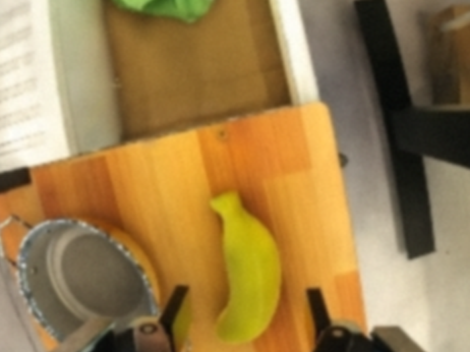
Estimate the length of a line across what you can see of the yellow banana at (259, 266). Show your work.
Real span ≈ 2.9 cm
Endpoints: (226, 267), (281, 266)
Apparent span = √((281 − 226)² + (267 − 266)²) = 55 px
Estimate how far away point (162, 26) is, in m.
0.28
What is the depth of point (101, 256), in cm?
20.3
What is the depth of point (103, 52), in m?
0.28
